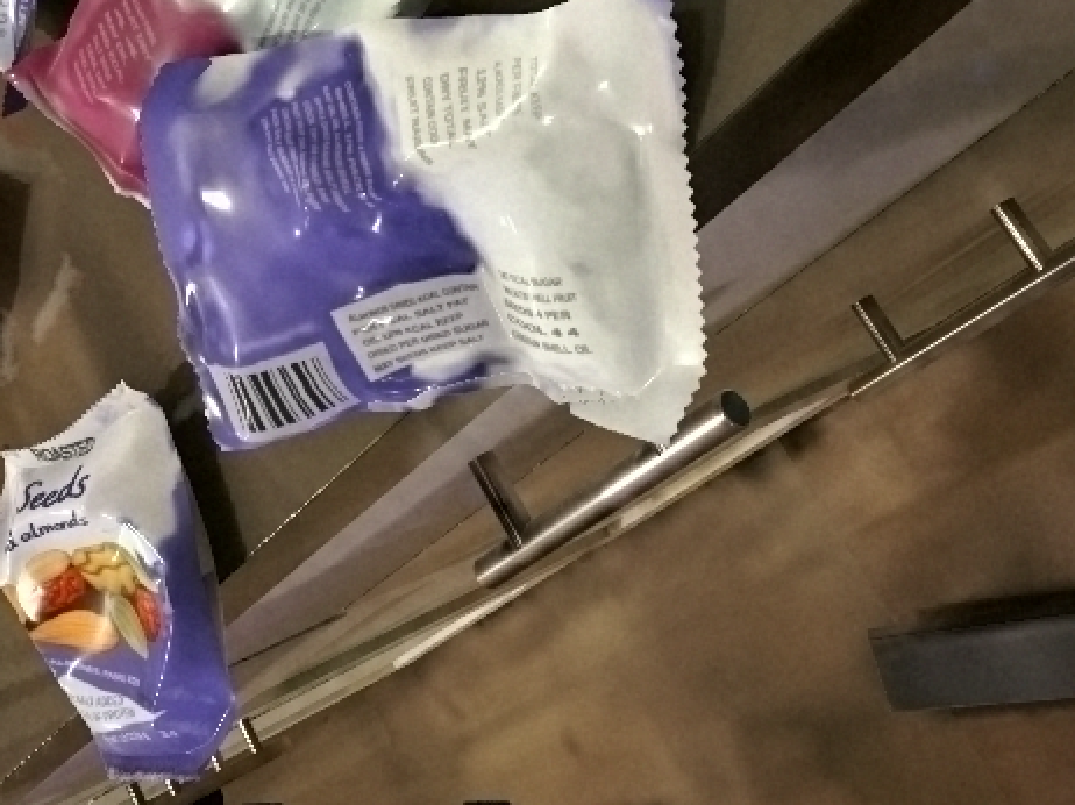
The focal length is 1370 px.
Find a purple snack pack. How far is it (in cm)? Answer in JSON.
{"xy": [152, 657], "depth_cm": 33.3}
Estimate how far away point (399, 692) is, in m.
1.928
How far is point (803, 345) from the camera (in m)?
0.643
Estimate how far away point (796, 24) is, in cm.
19.0
